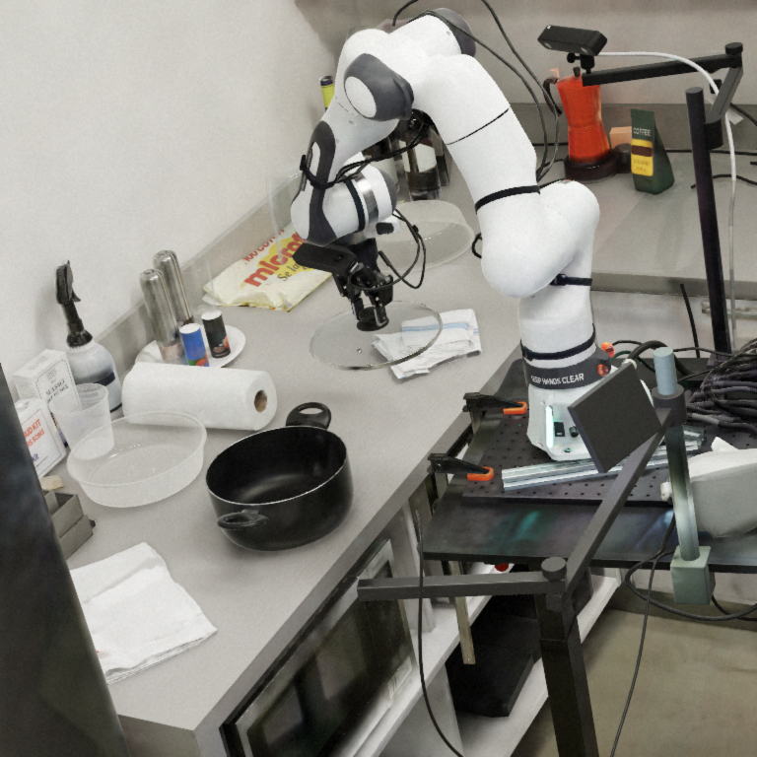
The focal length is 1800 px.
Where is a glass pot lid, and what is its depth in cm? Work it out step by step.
Position in the image: (369, 340)
Opposite edges: (309, 352), (441, 319)
Span in the image = √((441 − 309)² + (352 − 319)²) = 136 px
Actual span ≈ 24.6 cm
Depth = focal length × actual span / span in the image = 1800 × 24.6 / 136 = 325.6 cm
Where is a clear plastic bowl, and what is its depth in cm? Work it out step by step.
Position in the image: (136, 444)
Opposite edges: (74, 480), (206, 436)
Span in the image = √((206 − 74)² + (480 − 436)²) = 139 px
Actual span ≈ 24.5 cm
Depth = focal length × actual span / span in the image = 1800 × 24.5 / 139 = 317.3 cm
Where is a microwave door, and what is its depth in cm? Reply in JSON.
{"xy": [313, 696], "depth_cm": 296.6}
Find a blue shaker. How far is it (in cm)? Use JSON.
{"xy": [197, 353], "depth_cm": 356.8}
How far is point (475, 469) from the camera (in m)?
2.831
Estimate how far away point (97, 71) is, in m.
3.531
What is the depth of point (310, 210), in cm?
295.6
